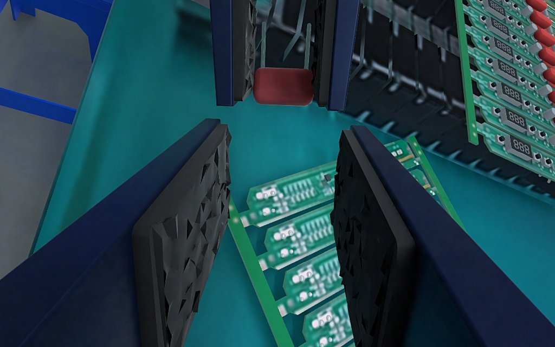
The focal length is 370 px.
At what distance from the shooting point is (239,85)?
0.262 feet

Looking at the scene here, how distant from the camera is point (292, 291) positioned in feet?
0.44

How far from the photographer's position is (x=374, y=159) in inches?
2.47

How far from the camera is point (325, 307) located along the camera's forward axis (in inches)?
5.36

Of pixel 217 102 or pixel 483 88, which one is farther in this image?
pixel 483 88

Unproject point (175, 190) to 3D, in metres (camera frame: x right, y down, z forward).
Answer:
(-0.014, 0.002, 0.050)

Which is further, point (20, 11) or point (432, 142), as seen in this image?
point (20, 11)

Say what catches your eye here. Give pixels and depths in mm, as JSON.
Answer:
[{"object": "green circuit board panel", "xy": [300, 279], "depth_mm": 136}, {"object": "red capacitor", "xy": [269, 91], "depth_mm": 97}]

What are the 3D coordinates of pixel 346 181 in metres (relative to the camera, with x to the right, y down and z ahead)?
(0.014, 0.002, 0.074)

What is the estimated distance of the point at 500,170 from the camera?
213 millimetres

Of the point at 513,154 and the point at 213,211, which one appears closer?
the point at 213,211

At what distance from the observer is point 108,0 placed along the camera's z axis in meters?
0.51

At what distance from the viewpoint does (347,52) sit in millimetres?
76

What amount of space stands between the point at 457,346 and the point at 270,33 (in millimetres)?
143

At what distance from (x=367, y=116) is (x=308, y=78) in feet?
0.32

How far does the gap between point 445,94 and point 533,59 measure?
9.8cm

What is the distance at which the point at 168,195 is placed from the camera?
48mm

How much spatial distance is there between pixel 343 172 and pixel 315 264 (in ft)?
0.24
